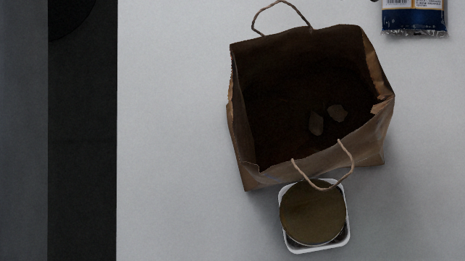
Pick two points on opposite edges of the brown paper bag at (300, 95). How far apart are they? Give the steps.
Real size ≈ 22.6 cm
Edge pixels: (227, 95), (395, 95)
Size in pixels = 395 - 227 = 168 px
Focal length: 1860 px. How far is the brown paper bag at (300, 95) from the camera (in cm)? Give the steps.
Depth = focal length * real size / size in pixels = 1860 * 22.6 / 168 = 250.2 cm
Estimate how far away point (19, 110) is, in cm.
309.4
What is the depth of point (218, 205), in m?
2.700
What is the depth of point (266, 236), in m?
2.690
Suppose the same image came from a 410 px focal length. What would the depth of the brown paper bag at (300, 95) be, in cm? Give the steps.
Depth = focal length * real size / size in pixels = 410 * 22.6 / 168 = 55.2 cm
